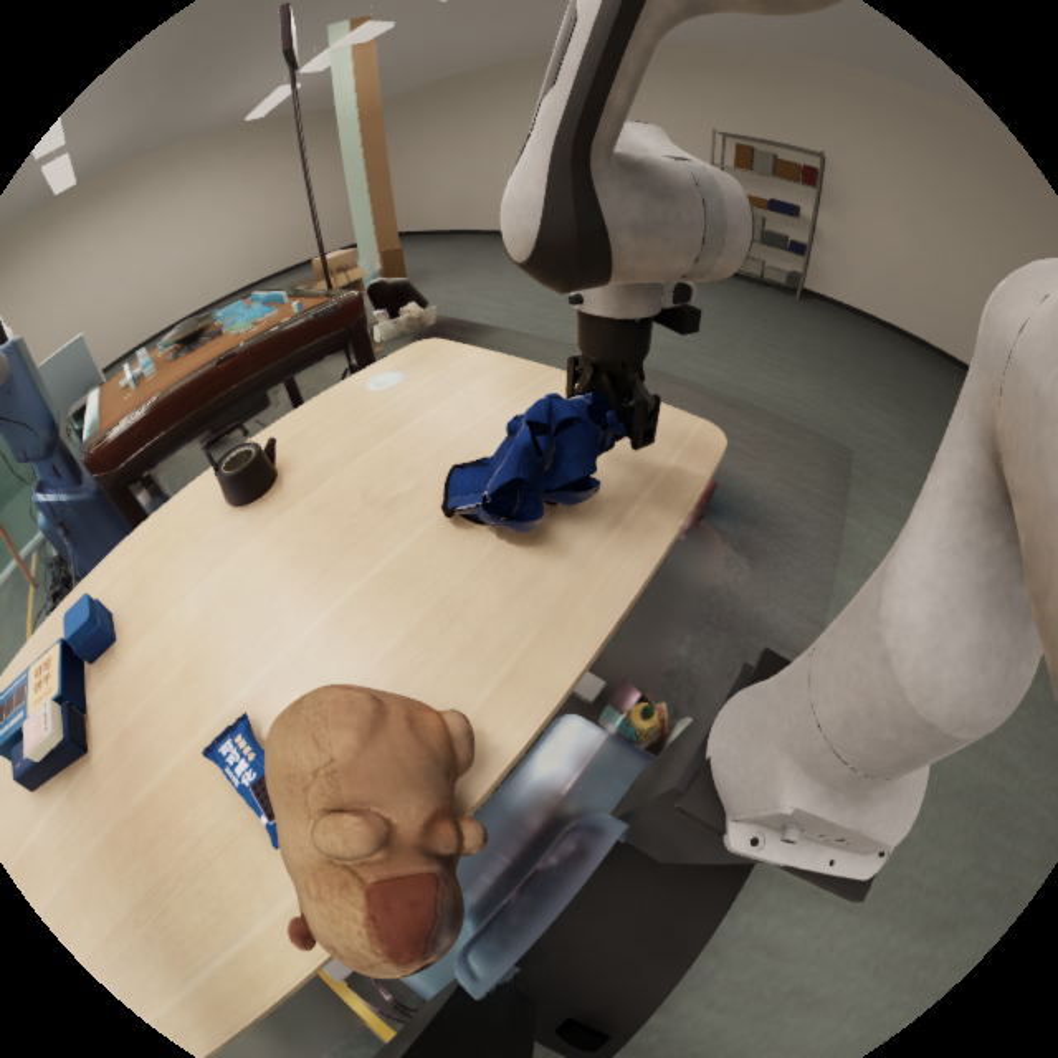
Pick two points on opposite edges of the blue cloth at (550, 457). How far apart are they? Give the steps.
Actual span ~ 19.9 cm
Opposite edges: (461, 517), (614, 414)
Apparent span = sqrt((614 - 461)**2 + (517 - 414)**2) = 184 px
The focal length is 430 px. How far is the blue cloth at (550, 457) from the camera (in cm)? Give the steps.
Depth = focal length * actual span / apparent span = 430 * 19.9 / 184 = 46.5 cm
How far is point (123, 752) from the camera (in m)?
0.28
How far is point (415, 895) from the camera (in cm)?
16.7
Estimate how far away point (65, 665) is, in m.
0.30
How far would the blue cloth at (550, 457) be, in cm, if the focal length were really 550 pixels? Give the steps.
Depth = focal length * actual span / apparent span = 550 * 19.9 / 184 = 59.5 cm
